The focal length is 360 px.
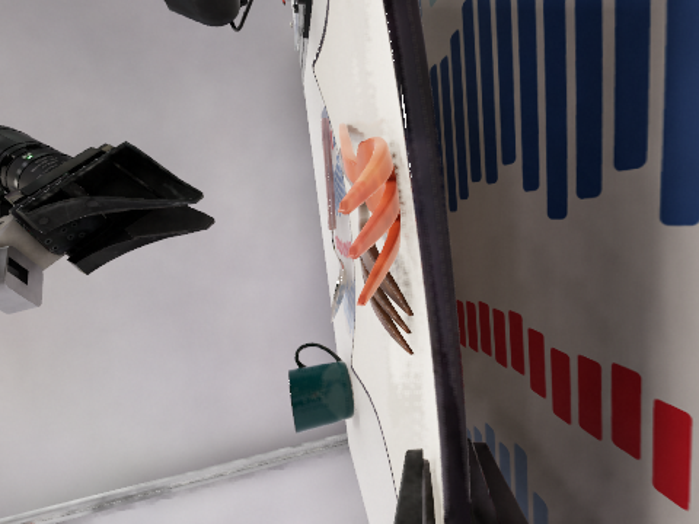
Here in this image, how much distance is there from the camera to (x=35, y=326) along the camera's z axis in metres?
0.717

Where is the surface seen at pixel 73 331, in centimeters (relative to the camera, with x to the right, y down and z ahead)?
(-48.9, 12.5, 72.6)

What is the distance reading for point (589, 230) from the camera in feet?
0.206

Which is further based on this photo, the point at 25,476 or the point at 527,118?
the point at 25,476

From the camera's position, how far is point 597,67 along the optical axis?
57 millimetres

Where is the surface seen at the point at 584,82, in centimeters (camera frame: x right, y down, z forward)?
(4.2, -3.2, 6.0)

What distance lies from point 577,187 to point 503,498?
0.195 ft

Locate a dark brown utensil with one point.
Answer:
[392,288]

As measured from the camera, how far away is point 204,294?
75.2cm

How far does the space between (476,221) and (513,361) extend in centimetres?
4.1

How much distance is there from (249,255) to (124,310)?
0.242 m

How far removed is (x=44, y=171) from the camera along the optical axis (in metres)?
0.349

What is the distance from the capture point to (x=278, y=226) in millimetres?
757

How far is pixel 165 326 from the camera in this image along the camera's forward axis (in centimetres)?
74.9

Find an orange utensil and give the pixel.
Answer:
(382, 205)

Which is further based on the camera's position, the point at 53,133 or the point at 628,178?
the point at 53,133

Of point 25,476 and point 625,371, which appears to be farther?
point 25,476

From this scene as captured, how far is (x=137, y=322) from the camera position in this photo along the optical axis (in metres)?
0.740

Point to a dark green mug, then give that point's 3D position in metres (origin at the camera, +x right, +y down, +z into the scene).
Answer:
(319, 408), at (-0.036, 0.200, 0.507)

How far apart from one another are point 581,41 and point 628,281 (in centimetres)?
4.3
